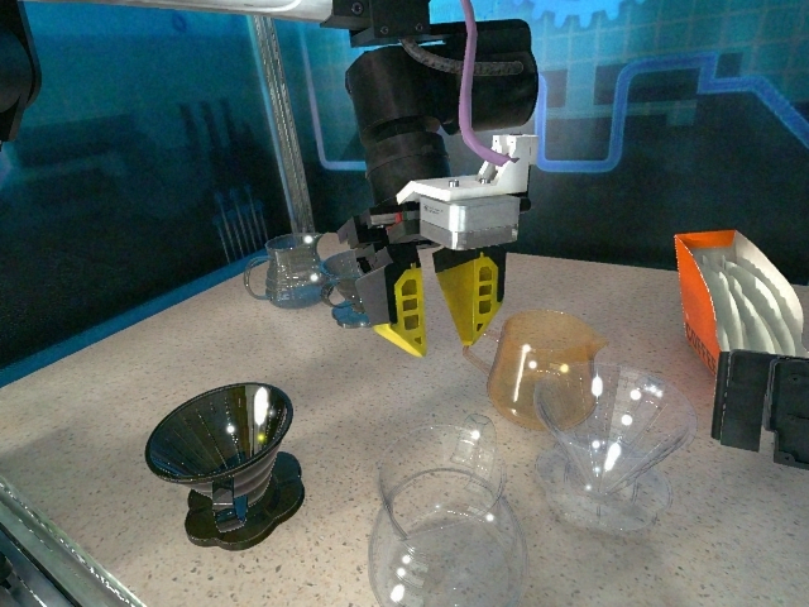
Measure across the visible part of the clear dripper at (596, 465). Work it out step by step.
Real size ≈ 12.6 cm
Endpoints: (577, 525), (630, 365)
Size in the image = √((630 − 577)² + (525 − 365)²) = 169 px
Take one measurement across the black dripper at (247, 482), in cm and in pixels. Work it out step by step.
Real size ≈ 12.4 cm
Endpoints: (198, 395), (274, 530)
Size in the image = √((274 − 198)² + (530 − 395)²) = 155 px
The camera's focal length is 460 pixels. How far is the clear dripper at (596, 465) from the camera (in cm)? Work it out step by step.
Distance from the camera = focal length × real size / size in the image = 460 × 12.6 / 169 = 34.3 cm
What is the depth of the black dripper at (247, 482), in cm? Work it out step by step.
Distance from the camera = focal length × real size / size in the image = 460 × 12.4 / 155 = 36.8 cm
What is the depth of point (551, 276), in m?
0.72
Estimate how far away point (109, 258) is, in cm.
74.2
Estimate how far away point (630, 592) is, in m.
0.29
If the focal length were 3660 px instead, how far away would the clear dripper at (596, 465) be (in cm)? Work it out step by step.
Distance from the camera = focal length × real size / size in the image = 3660 × 12.6 / 169 = 272.9 cm
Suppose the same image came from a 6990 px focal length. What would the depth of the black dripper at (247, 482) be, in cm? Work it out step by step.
Distance from the camera = focal length × real size / size in the image = 6990 × 12.4 / 155 = 559.2 cm
